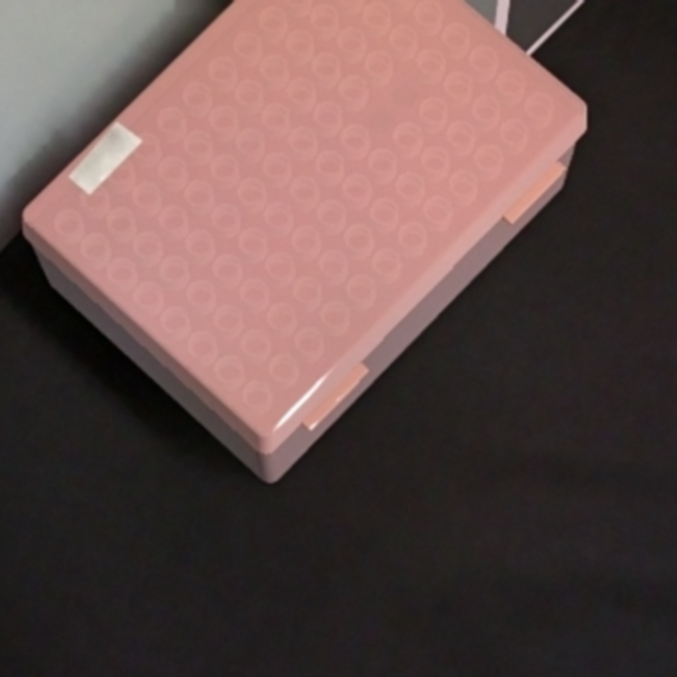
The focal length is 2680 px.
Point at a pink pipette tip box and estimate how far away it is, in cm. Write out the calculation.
Location: (356, 183)
Edges: (134, 362), (475, 11)
Size in the image = sqrt((475 - 134)^2 + (362 - 11)^2) = 489 px
Physical size ≈ 12.0 cm
Distance = focal length * physical size / size in the image = 2680 * 12.0 / 489 = 65.8 cm
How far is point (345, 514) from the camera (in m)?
0.679
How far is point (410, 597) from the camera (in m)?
0.671
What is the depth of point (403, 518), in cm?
67.7
